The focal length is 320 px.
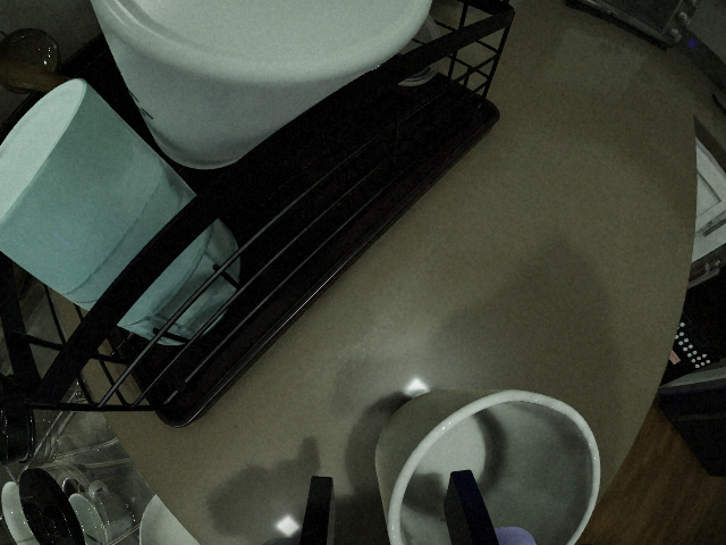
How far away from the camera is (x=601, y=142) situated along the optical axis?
258mm

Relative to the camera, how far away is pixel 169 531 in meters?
0.225

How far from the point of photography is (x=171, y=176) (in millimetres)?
118

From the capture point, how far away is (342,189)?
0.206m

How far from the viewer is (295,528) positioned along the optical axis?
0.481ft

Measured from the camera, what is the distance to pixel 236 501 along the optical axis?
0.151 meters

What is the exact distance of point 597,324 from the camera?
0.191 metres

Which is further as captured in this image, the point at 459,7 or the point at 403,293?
the point at 459,7

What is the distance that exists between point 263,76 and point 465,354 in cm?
18.4

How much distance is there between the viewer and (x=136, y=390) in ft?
0.569

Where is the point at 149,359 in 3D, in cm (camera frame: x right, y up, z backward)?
(-14.7, -5.9, -17.8)

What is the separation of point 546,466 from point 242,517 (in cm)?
17.7

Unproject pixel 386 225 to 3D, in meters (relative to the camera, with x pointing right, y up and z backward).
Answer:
(0.015, 0.029, -0.196)

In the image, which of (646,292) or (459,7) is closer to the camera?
(646,292)

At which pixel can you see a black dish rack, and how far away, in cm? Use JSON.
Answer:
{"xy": [305, 174], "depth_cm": 22.7}

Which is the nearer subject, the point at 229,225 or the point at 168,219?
the point at 168,219

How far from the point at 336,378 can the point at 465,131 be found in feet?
0.728

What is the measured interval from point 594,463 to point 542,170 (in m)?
0.237
